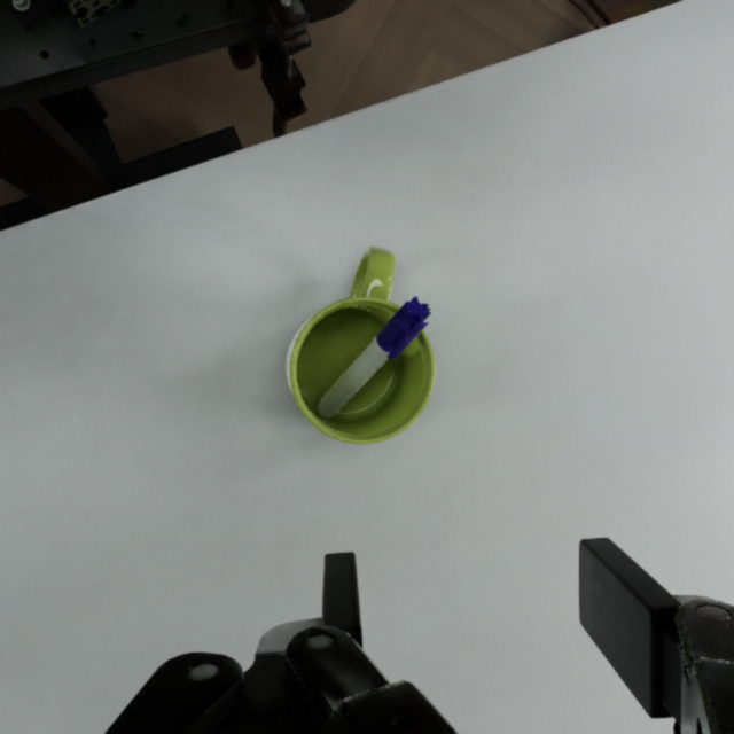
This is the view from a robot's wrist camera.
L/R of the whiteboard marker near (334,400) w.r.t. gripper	left
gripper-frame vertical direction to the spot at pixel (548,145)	up
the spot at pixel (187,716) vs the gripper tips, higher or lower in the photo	lower
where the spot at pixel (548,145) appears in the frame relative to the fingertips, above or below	above
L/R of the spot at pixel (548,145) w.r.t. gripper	right
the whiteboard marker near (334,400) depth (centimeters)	45.3
